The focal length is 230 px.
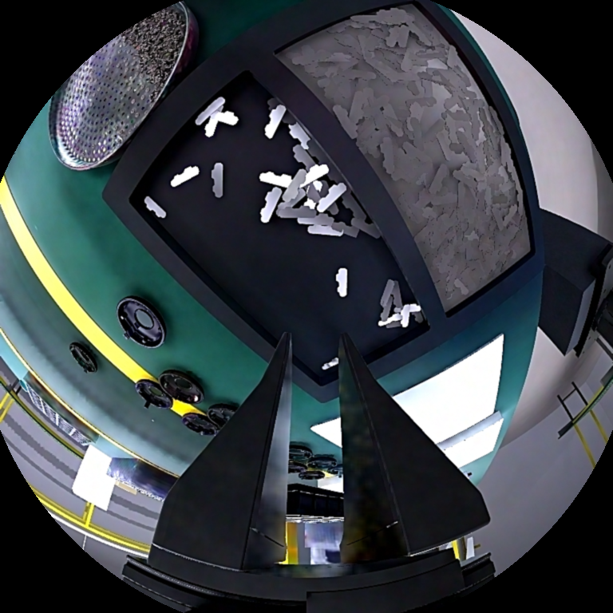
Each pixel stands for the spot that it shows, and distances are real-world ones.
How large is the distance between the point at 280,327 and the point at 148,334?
10.2cm

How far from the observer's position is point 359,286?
119 millimetres

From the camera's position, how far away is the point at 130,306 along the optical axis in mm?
126

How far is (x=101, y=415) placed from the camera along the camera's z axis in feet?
0.858

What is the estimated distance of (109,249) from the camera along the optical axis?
10.5 cm

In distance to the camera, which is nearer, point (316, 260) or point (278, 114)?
point (278, 114)

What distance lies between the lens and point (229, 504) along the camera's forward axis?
0.031m

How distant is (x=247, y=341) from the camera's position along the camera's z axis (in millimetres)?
128

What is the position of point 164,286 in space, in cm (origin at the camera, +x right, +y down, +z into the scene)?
(-8.8, -1.2, 12.2)

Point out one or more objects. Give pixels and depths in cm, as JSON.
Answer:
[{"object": "white slab", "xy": [482, 440], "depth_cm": 25.7}, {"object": "black parts tray", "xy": [226, 256], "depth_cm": 10.9}, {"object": "white sheet", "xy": [472, 392], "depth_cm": 18.7}]

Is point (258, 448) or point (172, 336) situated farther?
point (172, 336)

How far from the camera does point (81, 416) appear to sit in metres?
0.300

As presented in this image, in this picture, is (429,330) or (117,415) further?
(117,415)

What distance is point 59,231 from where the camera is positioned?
0.092 metres

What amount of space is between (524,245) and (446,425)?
0.236 meters

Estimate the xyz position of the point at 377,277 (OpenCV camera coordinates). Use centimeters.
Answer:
(3.7, -1.5, 11.5)

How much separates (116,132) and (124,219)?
0.052 meters

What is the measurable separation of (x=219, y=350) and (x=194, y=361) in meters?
0.029
